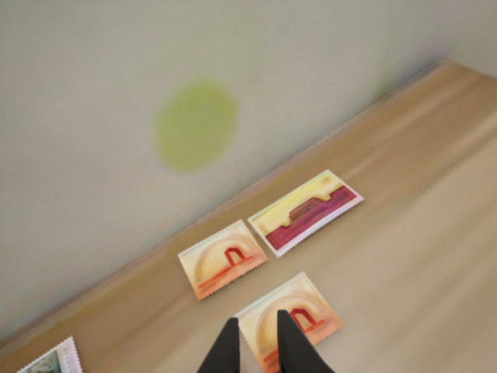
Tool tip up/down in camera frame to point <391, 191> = up
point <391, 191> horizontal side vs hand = right
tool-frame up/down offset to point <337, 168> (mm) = up by 22
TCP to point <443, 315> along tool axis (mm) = 28
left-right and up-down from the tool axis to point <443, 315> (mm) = right by 82 / down by 20
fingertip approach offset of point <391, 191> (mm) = 88
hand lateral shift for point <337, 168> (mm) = right by 52
